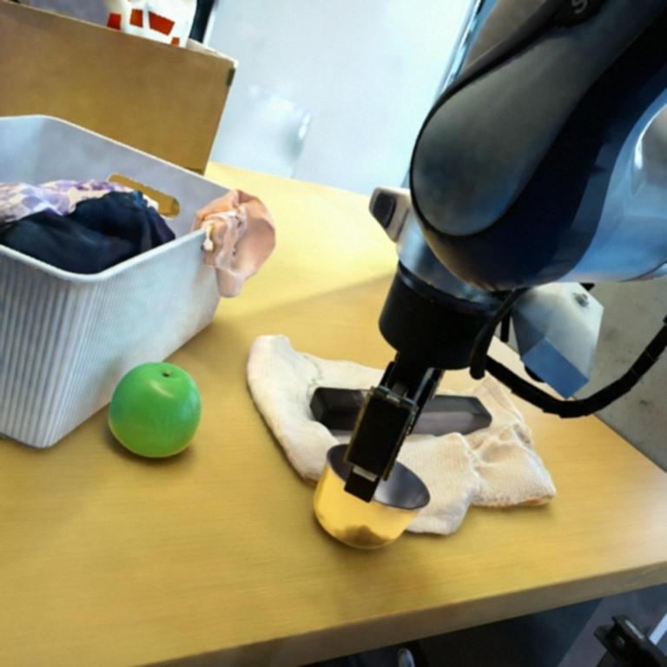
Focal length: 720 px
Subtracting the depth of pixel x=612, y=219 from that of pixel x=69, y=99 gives 26.8 in.
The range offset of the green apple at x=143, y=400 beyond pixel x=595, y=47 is 12.8 in.
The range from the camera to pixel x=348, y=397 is 29.8 in.
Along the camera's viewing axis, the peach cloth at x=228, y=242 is 29.2 in out.
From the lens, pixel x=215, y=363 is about 31.8 in away.
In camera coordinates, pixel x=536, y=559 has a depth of 26.8 in.
